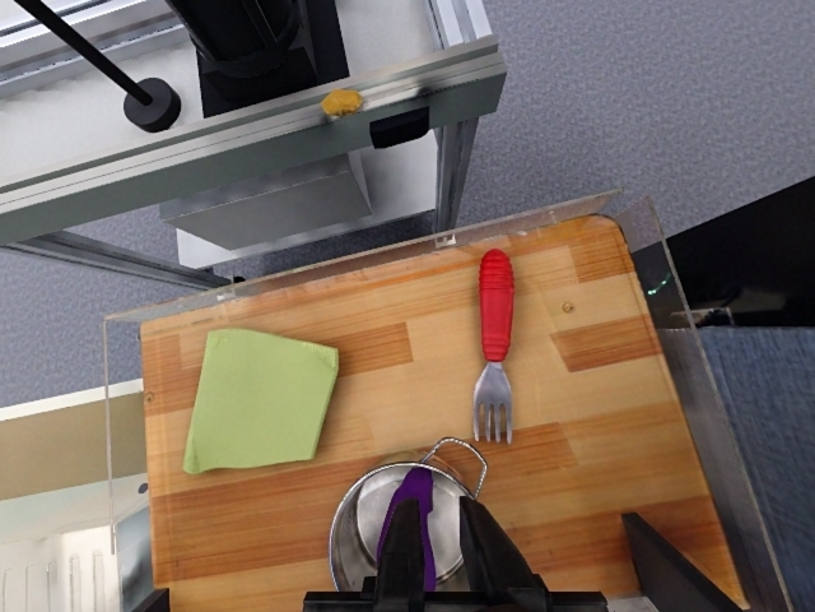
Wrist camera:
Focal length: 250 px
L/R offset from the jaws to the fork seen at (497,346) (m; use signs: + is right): 0.04
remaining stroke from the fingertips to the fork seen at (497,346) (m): 0.04
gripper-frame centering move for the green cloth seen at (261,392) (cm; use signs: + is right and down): (-12, -5)
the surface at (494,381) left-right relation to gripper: right
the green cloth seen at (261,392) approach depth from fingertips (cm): 5
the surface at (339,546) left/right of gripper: left
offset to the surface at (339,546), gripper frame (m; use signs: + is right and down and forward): (-0.06, 0.04, 0.03)
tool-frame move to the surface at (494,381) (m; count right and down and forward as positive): (0.04, -0.06, 0.04)
